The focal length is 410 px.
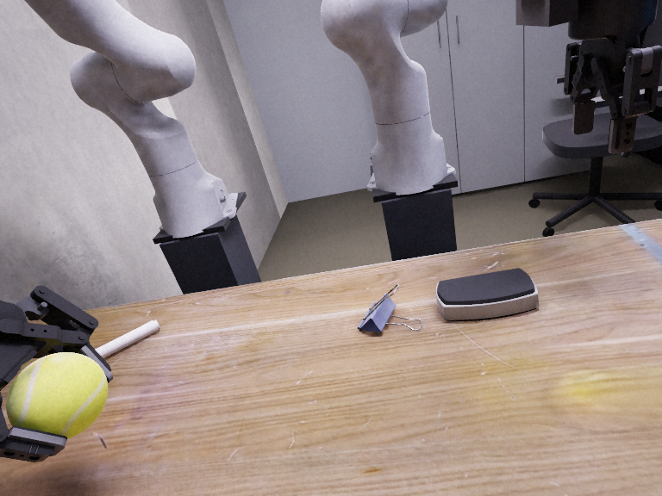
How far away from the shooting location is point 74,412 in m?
0.30

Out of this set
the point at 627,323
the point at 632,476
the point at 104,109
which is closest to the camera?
the point at 632,476

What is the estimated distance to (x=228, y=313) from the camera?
607mm

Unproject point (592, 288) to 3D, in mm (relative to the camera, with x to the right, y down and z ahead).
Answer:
(306, 47, 479)

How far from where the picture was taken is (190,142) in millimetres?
873

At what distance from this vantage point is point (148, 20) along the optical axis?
5.882ft

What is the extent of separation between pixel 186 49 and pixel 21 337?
0.63 metres

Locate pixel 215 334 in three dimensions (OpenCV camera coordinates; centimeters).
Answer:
(-16.0, 12.1, 57.0)

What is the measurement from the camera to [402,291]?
55.7cm

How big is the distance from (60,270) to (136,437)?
0.90 meters

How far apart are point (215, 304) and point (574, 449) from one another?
1.620ft

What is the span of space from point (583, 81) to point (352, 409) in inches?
17.82

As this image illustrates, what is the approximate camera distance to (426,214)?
0.84 metres

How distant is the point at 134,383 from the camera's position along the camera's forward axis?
1.700ft

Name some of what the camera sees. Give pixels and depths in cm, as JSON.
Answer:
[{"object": "whiteboard eraser", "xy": [517, 295], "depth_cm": 46.1}, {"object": "yellow tennis ball", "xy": [81, 394], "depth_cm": 30.4}, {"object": "grey paper clamp", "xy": [372, 323], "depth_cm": 50.7}]

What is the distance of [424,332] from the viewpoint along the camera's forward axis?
479mm

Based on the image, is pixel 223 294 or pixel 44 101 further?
pixel 44 101

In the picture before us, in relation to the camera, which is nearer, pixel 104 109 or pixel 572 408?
pixel 572 408
